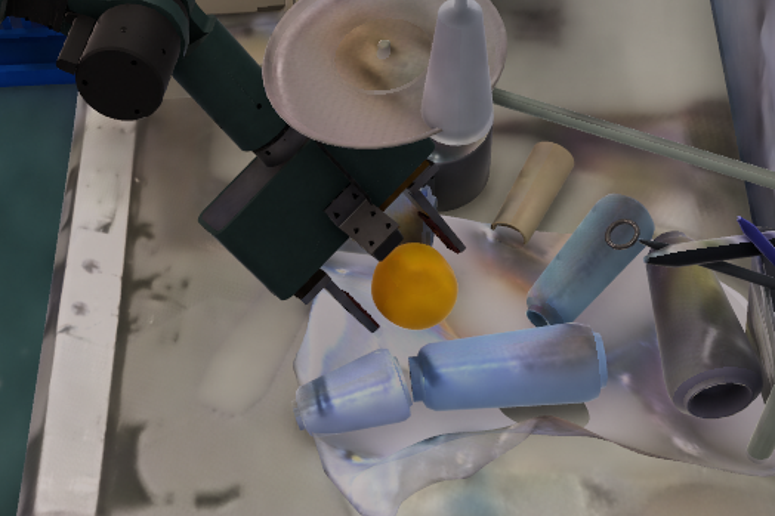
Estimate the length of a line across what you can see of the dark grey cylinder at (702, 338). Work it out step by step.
Physical span: about 5.5 cm
Edges: (658, 345), (743, 332)
Apparent span = sqrt((743 - 658)^2 + (345 - 332)^2) = 86 px
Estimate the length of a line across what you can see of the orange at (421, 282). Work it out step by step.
Physical span: about 6.0 cm
Edges: (383, 315), (446, 261)
Apparent span = sqrt((446 - 383)^2 + (315 - 261)^2) = 83 px
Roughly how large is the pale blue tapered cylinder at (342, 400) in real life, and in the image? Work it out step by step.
Physical span: about 7.9 cm
Edges: (296, 416), (405, 380)
Apparent span = sqrt((405 - 296)^2 + (416 - 380)^2) = 115 px
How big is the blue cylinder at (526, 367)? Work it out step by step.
Physical span: about 13.0 cm
Edges: (411, 381), (606, 359)
Apparent span = sqrt((606 - 411)^2 + (381 - 359)^2) = 196 px
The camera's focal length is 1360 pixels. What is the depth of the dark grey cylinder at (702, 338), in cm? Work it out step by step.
Distance from the camera = focal length * physical span / apparent span = 1360 * 5.5 / 86 = 87.0 cm
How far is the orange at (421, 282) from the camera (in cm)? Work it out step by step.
Distance from the camera = focal length * physical span / apparent span = 1360 * 6.0 / 83 = 98.3 cm
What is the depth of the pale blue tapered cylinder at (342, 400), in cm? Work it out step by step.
Distance from the camera = focal length * physical span / apparent span = 1360 * 7.9 / 115 = 93.4 cm
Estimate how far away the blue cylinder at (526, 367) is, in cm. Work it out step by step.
Distance from the camera = focal length * physical span / apparent span = 1360 * 13.0 / 196 = 90.2 cm
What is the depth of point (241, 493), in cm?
93.8
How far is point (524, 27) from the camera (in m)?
1.15
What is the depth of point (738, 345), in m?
0.89
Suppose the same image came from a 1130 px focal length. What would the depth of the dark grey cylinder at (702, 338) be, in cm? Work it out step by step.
Distance from the camera = focal length * physical span / apparent span = 1130 * 5.5 / 86 = 72.3 cm
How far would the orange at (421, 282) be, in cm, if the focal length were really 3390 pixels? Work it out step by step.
Distance from the camera = focal length * physical span / apparent span = 3390 * 6.0 / 83 = 245.1 cm
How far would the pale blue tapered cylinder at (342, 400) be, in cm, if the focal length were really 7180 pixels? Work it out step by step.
Distance from the camera = focal length * physical span / apparent span = 7180 * 7.9 / 115 = 493.2 cm
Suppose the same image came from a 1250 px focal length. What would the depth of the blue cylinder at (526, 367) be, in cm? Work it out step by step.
Distance from the camera = focal length * physical span / apparent span = 1250 * 13.0 / 196 = 82.9 cm
